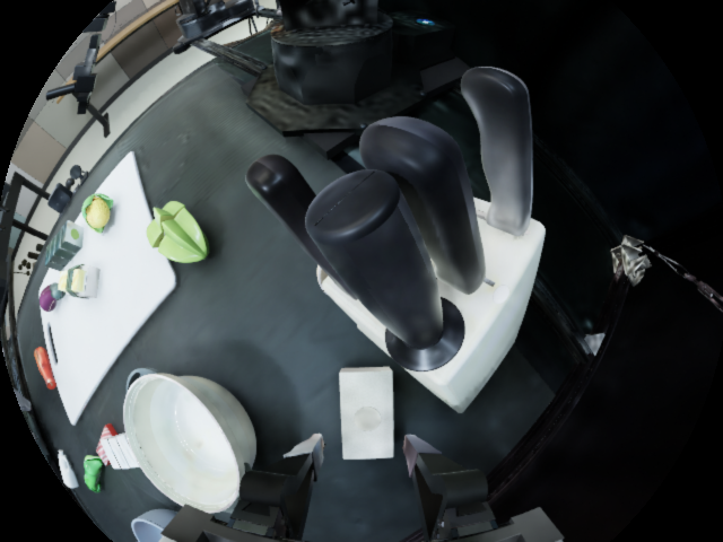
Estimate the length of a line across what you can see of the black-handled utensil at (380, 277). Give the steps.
Real size: about 1.5 cm
Edges: (351, 292), (429, 253)
Apparent size = sqrt((429 - 351)^2 + (292 - 253)^2) = 87 px
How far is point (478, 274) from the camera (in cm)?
6.5
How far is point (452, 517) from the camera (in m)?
0.061
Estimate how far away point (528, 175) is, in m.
0.058
